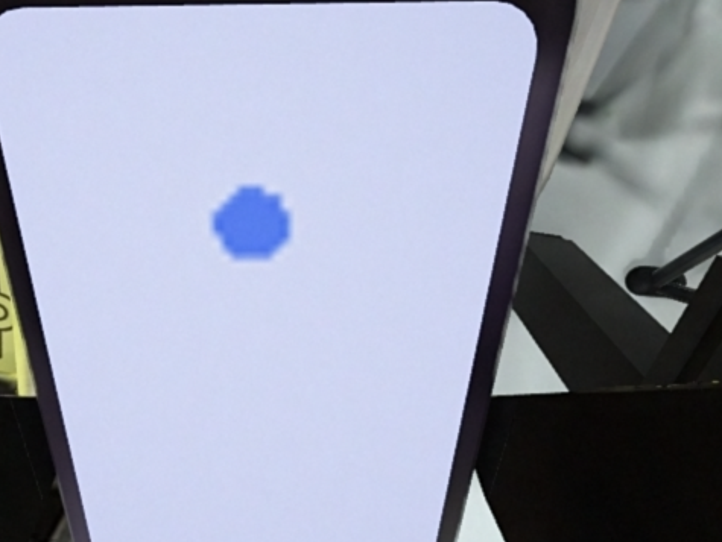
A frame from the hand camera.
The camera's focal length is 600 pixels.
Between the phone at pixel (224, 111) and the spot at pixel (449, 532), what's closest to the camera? the phone at pixel (224, 111)
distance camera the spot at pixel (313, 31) ~7.3 centimeters
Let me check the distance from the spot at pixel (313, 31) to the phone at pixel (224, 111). ~1.4 centimeters
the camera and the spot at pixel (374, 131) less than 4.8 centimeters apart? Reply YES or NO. NO
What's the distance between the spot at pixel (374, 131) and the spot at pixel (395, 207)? ~1.1 centimeters
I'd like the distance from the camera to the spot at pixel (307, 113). ~7.7 centimeters
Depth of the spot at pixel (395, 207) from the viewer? ~8.4 centimeters
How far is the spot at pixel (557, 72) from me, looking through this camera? ~8.0 centimeters
